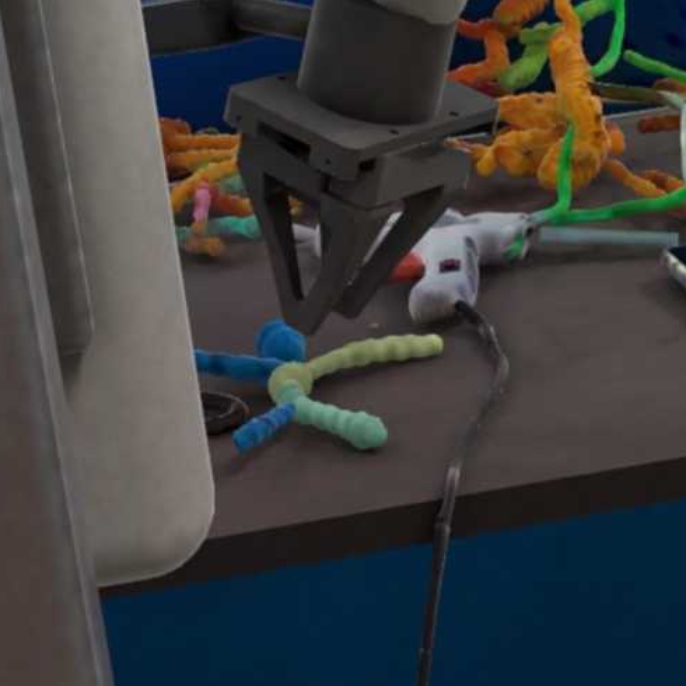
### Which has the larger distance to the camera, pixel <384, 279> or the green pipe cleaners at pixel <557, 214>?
green pipe cleaners at pixel <557, 214>

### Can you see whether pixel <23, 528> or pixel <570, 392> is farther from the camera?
pixel <570, 392>

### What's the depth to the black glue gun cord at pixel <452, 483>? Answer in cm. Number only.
98.2

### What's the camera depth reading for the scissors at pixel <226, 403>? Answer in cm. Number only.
110.4

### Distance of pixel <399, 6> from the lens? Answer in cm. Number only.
95.7

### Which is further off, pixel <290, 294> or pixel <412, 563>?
pixel <412, 563>

